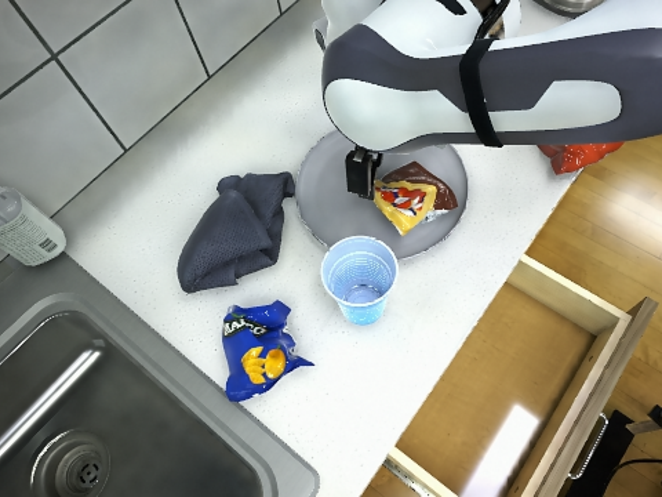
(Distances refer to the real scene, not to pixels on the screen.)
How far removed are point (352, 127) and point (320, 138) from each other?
0.469 meters

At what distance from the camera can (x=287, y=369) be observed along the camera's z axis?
1.946 ft

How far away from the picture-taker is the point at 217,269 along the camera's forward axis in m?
0.700

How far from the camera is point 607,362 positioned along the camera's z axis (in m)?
0.672

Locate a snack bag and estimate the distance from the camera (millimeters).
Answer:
[399, 193], 711 millimeters

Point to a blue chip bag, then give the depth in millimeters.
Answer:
(255, 344), 600 millimeters

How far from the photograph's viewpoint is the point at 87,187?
32.63 inches

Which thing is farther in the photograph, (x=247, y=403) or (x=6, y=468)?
(x=6, y=468)

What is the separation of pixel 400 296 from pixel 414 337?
0.203 ft

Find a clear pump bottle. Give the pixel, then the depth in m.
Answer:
[31,228], 0.702 m

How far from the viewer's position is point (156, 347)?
0.683 m

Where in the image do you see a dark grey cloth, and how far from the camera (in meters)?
(214, 247), 0.672 meters

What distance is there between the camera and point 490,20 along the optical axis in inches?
13.75

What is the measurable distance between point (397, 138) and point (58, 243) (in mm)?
609

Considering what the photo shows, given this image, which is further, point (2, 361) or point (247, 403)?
point (2, 361)

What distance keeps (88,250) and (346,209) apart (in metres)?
0.400

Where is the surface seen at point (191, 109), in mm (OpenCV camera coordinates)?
(-247, -246, 885)

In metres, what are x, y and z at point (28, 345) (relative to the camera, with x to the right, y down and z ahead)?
(-0.433, 0.139, 0.727)

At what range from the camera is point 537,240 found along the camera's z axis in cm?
162.8

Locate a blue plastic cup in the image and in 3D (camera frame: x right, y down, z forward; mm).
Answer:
(362,301), at (44, 74, 684)

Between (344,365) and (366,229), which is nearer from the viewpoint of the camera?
(344,365)

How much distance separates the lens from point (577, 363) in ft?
2.502
